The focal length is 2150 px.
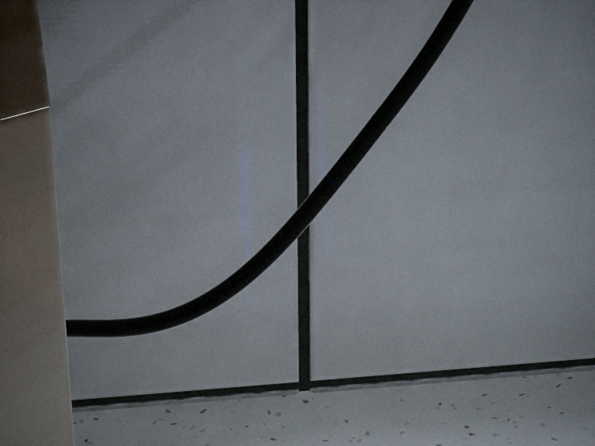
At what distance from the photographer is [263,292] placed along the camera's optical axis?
2.614ft

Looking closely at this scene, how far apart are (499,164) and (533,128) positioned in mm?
19

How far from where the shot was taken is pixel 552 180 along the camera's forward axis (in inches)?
30.80

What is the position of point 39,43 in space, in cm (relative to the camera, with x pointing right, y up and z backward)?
(-4.5, 3.1, -37.6)

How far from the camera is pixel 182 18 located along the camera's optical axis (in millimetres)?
726

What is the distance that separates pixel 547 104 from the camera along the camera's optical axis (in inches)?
30.04

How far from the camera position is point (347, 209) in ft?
2.56

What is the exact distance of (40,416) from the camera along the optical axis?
424 mm

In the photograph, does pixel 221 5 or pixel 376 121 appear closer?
pixel 376 121

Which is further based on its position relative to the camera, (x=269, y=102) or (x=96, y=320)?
(x=269, y=102)

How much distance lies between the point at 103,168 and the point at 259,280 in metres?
0.08

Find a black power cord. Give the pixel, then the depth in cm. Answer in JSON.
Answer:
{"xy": [275, 246], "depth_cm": 67.1}

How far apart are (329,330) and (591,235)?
0.10 m

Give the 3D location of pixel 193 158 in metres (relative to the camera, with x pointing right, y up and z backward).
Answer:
(-0.037, 0.023, -0.759)

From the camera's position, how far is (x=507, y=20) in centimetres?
74.1

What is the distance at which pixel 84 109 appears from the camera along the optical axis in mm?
742

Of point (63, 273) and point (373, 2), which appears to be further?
point (63, 273)

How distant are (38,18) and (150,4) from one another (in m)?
0.35
